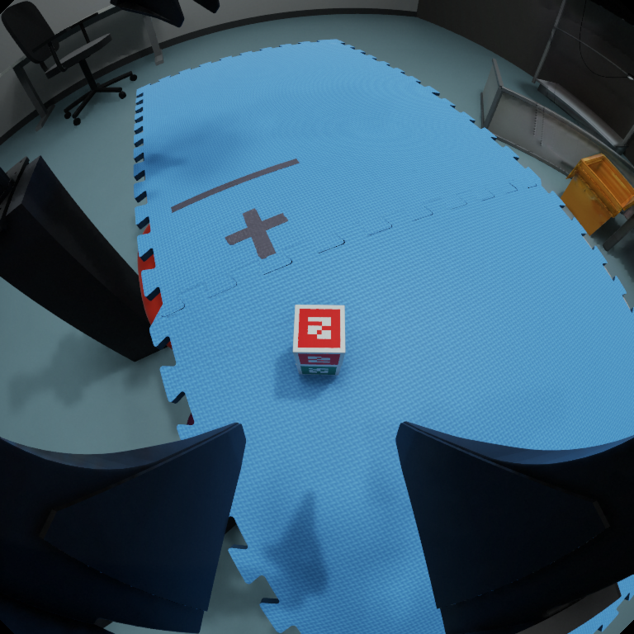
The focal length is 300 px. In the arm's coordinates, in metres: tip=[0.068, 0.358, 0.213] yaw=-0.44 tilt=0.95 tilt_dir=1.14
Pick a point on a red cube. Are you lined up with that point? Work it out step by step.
Red cube: pixel (324, 347)
Where the gripper would land if it went straight down: (321, 437)
Gap right in the image ≈ 0.002 m
Gap up in the image ≈ 0.054 m
Image right, in the arm's axes = (cos(yaw), sin(yaw)) = (cos(-0.44), sin(-0.44)) = (0.905, -0.426)
Image up, in the arm's axes = (-sin(yaw), cos(yaw)) = (0.426, 0.905)
Move = gap right × image right + gap up × image up = 0.002 × (0.905, -0.426) + 0.054 × (0.426, 0.905) = (0.025, 0.048) m
Goal = tip + move = (0.068, 0.358) + (0.025, 0.048) = (0.093, 0.406) m
Length of the move = √(0.025² + 0.048²) = 0.054 m
Lined up (within 0.02 m)? 0.054 ≥ 0.02, so no
